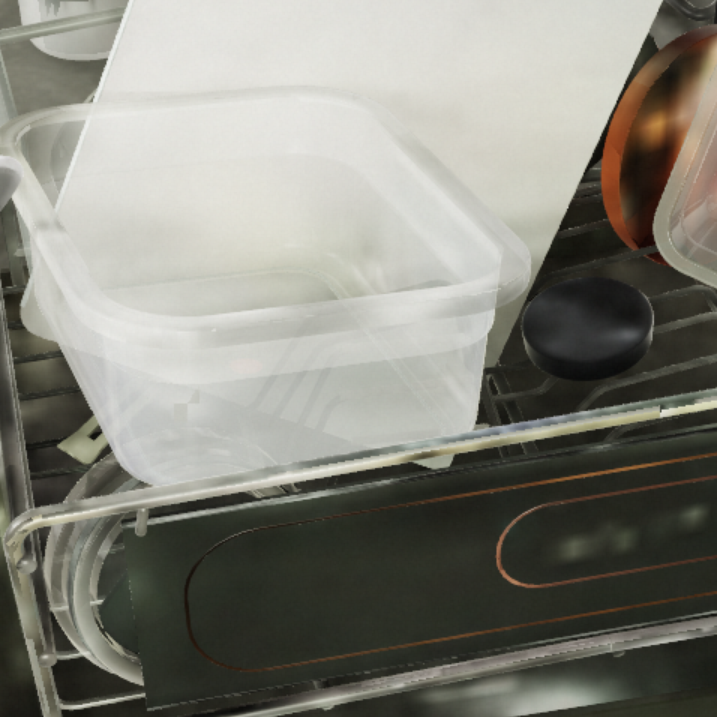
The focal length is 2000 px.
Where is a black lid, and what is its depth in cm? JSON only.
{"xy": [555, 318], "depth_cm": 72.7}
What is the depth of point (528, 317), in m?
0.730
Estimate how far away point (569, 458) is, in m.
0.591
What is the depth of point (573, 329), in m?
0.722
